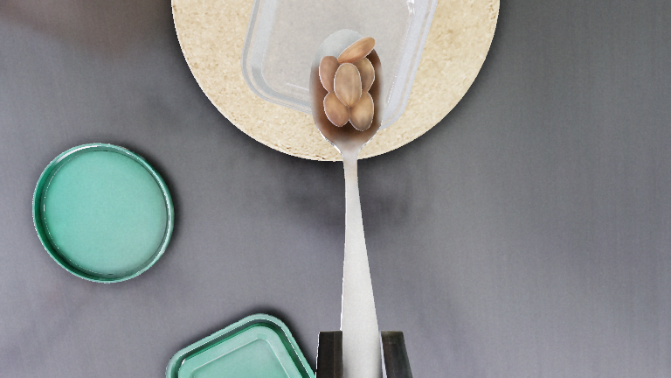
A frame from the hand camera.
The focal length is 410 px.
How far back from the lens is the green round lid at pixel <105, 198>? Give it in centimeters. -> 25.2
Straight-line distance, pixel <498, 264> to the green round lid at pixel <105, 198>? Give it in centimeters. -> 25.1
Could you estimate how far pixel <503, 157> is from the camera? Give it in centimeters. -> 24.9
